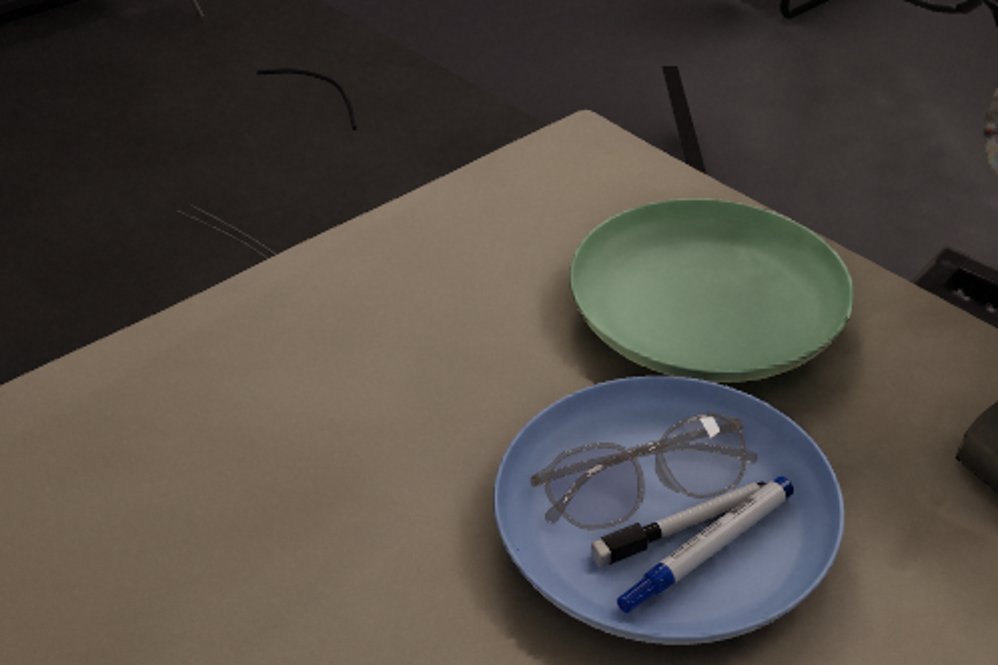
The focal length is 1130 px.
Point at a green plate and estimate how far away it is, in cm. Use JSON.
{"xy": [662, 315], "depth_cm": 76.4}
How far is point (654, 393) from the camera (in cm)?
68.9
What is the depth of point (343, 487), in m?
0.648
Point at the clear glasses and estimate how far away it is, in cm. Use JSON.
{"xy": [594, 491], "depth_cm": 62.8}
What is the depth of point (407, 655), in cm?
56.9
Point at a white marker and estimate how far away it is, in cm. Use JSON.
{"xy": [688, 555], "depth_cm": 59.8}
